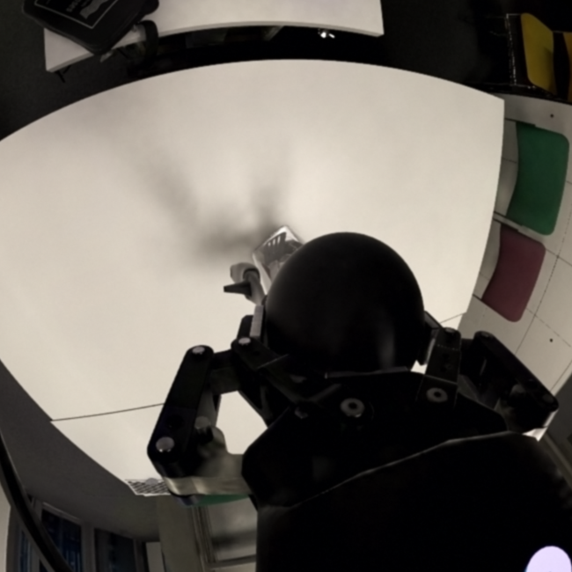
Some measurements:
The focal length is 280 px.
1. Find which of the green chair at pixel x=539, y=189 and the black box at pixel x=128, y=15 lies farther from the camera.
The green chair
2. What's the depth of point x=452, y=390 in this frame? In centimeters, please.
About 6.9 centimetres
3. depth of point x=323, y=266
In centimeters, please.
About 11.8 centimetres
4. Which of the two, point x=280, y=449 or point x=195, y=371, is further from the camera?
Point x=195, y=371
5. Looking at this photo, what's the depth of point x=450, y=524? In centimeters, please.
About 2.3 centimetres
6. Along the viewing direction, how far away is point x=260, y=436? In centimeters, please.
About 7.0 centimetres
